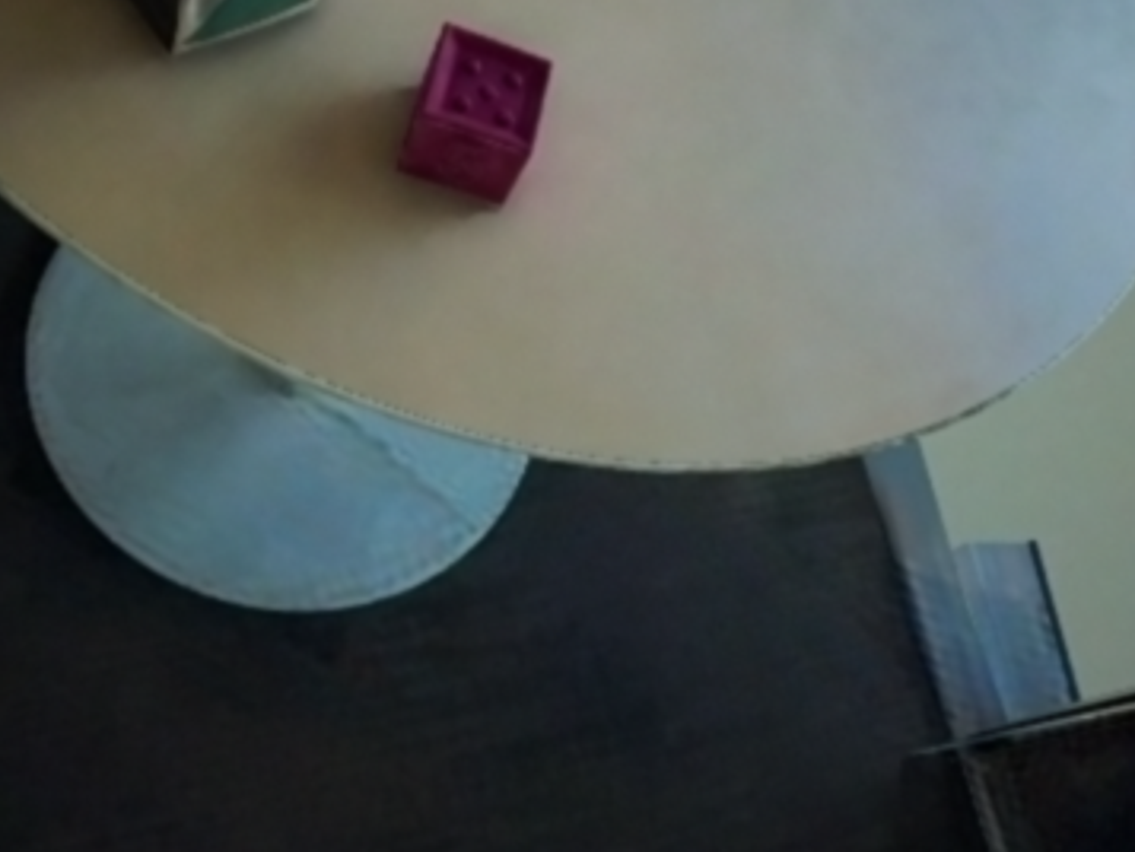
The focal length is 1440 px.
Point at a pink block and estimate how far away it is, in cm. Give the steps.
Position in the image: (456, 112)
Edge pixels: (452, 190), (502, 41)
Size in pixels = √((502 − 452)² + (190 − 41)²) = 157 px
Actual size ≈ 7.5 cm
Distance from the camera = focal length × actual size ÷ size in pixels = 1440 × 7.5 ÷ 157 = 68.8 cm
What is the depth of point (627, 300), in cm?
72.4
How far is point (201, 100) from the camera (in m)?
0.662
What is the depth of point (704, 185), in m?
0.767
